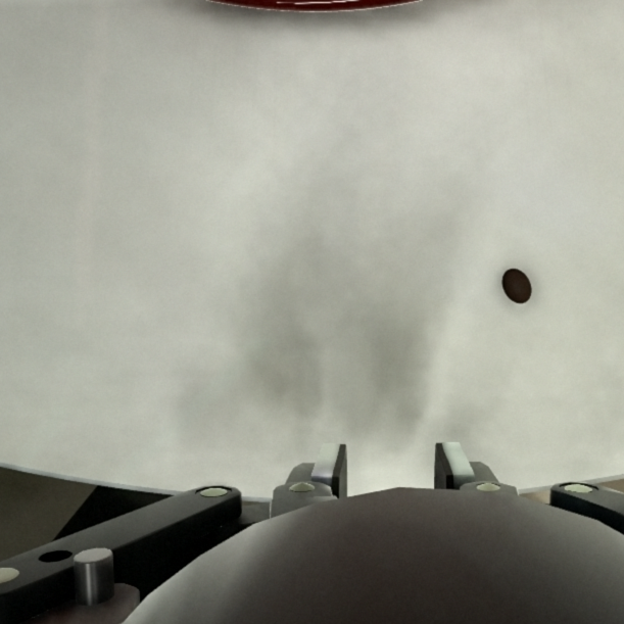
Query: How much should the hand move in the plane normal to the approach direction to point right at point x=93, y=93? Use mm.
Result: Go 83 millimetres to the left and 107 millimetres up.
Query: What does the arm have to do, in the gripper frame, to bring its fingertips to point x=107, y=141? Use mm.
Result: Measured from the fingertips in gripper coordinates, point x=107, y=141 lies 80 millimetres to the left, 94 millimetres up and 10 millimetres forward.
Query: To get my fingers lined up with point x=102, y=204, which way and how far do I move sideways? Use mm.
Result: Roughly 83 millimetres to the left for point x=102, y=204.
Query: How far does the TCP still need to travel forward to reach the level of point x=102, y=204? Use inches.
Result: That'd be 0.5 inches.
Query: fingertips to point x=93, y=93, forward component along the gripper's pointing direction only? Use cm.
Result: About 0.8 centimetres.
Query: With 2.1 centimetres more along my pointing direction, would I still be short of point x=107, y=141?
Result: No
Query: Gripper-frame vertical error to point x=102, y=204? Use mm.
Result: In gripper coordinates, the vertical correction needed to align with point x=102, y=204 is 77 millimetres up.
